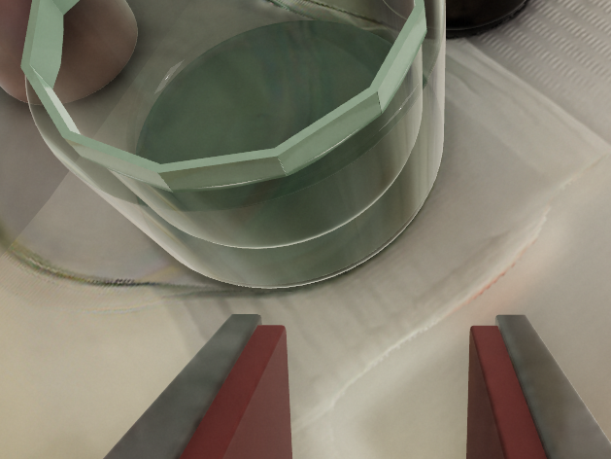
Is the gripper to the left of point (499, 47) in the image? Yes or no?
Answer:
yes
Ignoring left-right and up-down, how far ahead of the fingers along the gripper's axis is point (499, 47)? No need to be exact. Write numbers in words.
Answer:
nine centimetres
